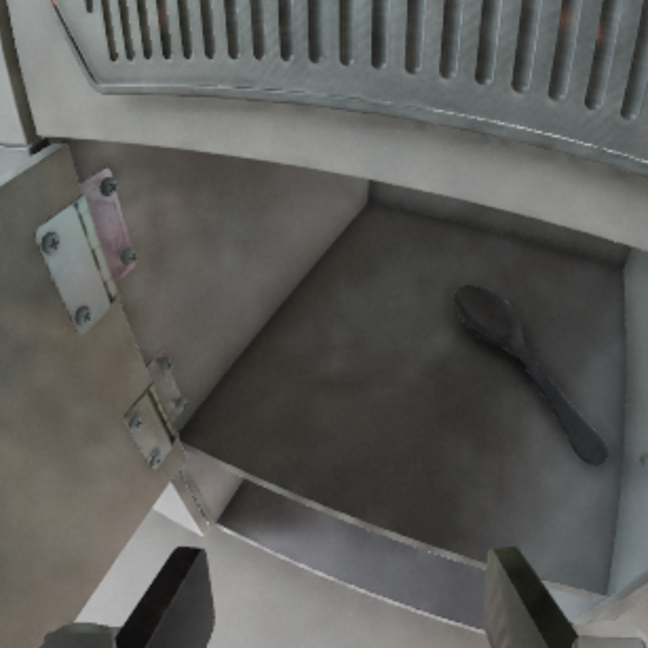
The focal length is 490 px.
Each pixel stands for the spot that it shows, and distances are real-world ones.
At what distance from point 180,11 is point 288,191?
21.9cm

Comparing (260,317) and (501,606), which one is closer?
(501,606)

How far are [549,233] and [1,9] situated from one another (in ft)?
1.305

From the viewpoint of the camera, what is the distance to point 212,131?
103mm

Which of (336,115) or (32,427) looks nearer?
(336,115)

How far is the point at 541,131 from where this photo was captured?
69 millimetres

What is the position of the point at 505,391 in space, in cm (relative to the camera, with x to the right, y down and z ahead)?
(10.7, 4.0, 27.5)

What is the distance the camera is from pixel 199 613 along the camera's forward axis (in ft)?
0.278

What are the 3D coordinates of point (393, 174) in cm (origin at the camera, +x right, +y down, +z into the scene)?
(1.3, -2.9, 9.1)

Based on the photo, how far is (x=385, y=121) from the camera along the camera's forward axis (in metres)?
0.084

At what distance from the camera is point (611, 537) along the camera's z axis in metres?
0.201

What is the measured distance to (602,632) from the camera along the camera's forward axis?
5.9 cm

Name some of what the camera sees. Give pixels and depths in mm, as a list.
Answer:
- spoon (475, 305): 328 mm

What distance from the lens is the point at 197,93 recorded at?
3.66 inches

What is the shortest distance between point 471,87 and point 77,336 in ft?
0.506

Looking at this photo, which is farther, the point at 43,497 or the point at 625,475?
the point at 625,475

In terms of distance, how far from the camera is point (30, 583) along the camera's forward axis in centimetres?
15.9

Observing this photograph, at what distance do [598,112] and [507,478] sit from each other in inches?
8.29
